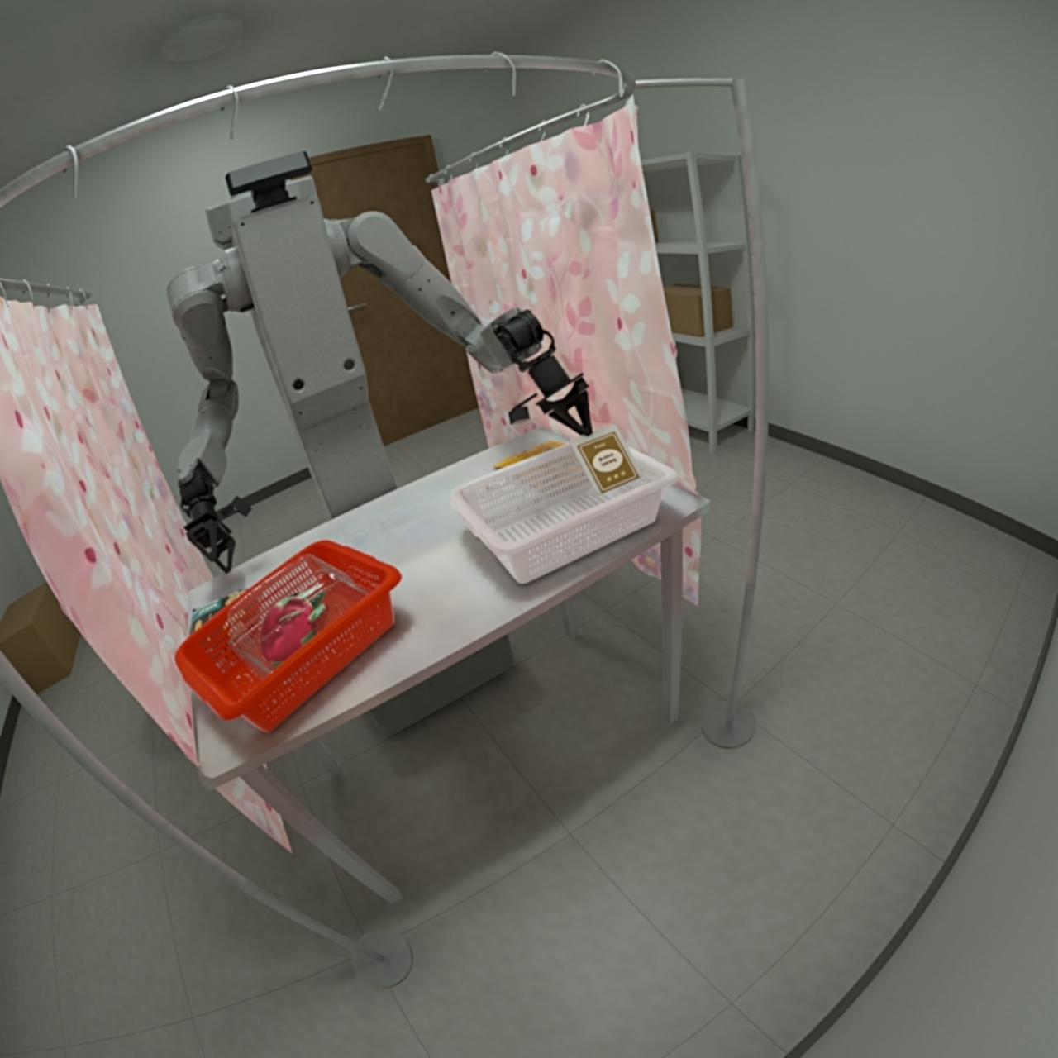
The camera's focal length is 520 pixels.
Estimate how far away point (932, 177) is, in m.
1.272
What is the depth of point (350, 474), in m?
1.206
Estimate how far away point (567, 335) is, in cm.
106.3
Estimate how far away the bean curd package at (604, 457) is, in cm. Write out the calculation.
True size ≈ 10.9 cm
Edges: (592, 433), (620, 486)
Size in pixels = √((620 − 592)² + (486 − 433)²) = 60 px
Distance = focal length × true size / size in pixels = 520 × 10.9 / 60 = 94.5 cm
